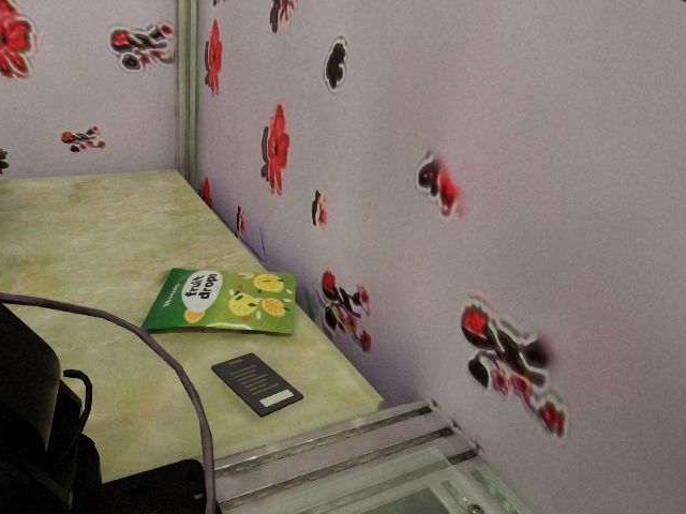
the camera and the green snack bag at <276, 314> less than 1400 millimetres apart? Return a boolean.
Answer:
true
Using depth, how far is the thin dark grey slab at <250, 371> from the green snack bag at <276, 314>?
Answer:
94 millimetres
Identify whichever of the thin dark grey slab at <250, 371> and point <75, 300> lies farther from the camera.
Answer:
point <75, 300>
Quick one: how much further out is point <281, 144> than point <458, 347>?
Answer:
257 millimetres
